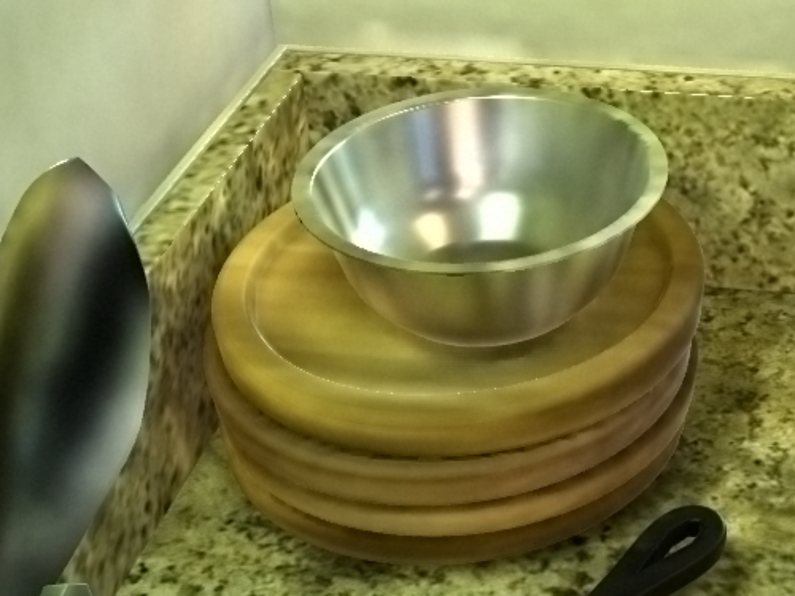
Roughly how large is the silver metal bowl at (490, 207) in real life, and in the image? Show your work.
Actual span ~ 12.4 cm
Edge pixels: (297, 216), (643, 216)
Span in the image = 643 - 297 = 346 px
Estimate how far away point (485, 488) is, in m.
0.645
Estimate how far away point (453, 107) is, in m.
0.737
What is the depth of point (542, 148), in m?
0.738
